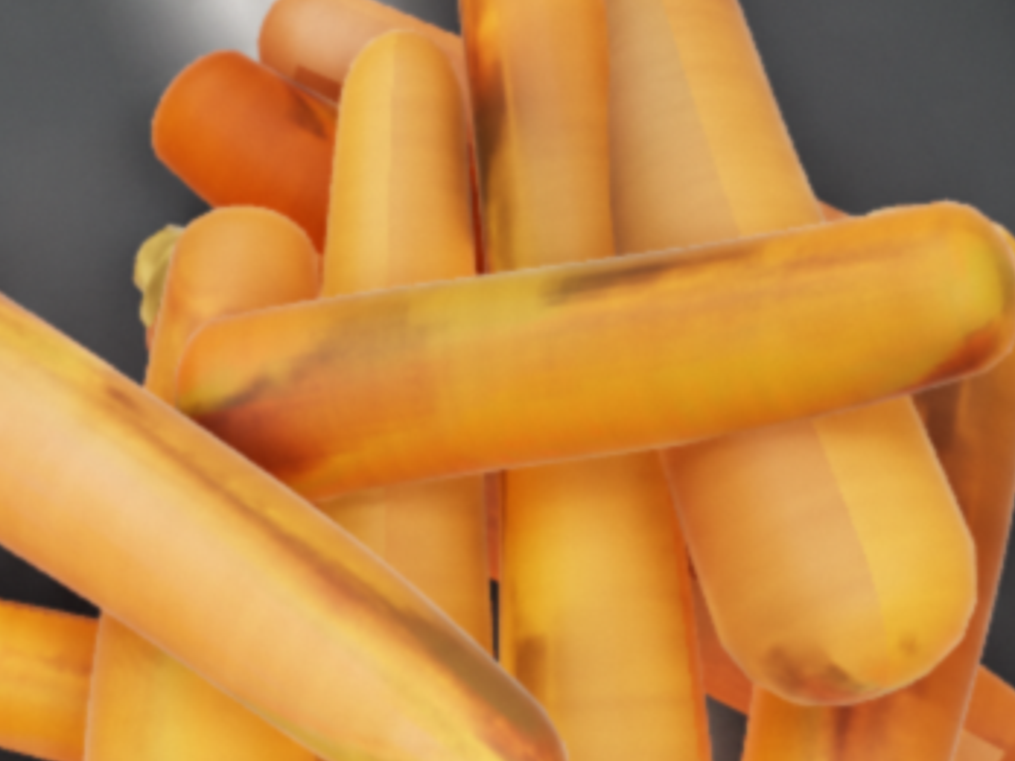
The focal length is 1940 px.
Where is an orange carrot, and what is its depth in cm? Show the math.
Pixel: (56, 450)
Endpoints: (94, 603), (205, 432)
Apparent size = √((205 - 94)² + (603 - 432)²) = 204 px
Real size ≈ 3.0 cm
Distance from the camera = focal length · real size / apparent size = 1940 · 3.0 / 204 = 28.5 cm
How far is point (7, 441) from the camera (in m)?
0.29
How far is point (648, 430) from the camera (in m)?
0.29
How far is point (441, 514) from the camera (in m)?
0.32
